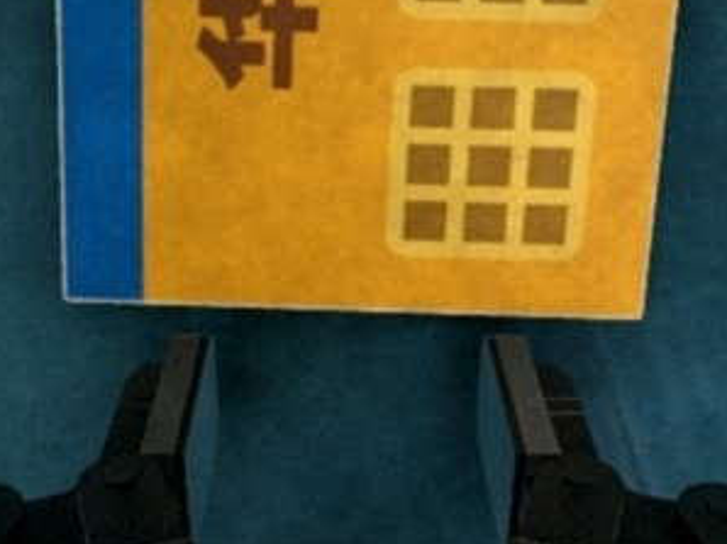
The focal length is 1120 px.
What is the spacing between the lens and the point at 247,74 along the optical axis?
0.562 ft

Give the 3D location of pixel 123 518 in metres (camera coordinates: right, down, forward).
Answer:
(-0.032, 0.033, 0.147)

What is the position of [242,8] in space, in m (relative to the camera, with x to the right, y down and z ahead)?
(-0.018, -0.040, 0.170)

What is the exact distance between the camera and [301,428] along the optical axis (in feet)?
0.683

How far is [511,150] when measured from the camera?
175 mm

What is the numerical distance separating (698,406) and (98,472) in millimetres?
113

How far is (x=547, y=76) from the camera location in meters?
0.173

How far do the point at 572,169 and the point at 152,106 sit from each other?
0.215ft

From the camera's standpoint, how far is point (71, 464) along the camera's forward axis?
8.20 inches

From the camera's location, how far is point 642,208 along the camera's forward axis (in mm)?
177

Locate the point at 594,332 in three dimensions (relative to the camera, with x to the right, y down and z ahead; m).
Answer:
(0.042, 0.011, 0.206)

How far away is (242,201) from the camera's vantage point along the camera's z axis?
17.5cm

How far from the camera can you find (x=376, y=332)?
0.205 metres

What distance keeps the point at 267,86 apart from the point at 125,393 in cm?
5.5

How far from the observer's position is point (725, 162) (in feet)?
0.658
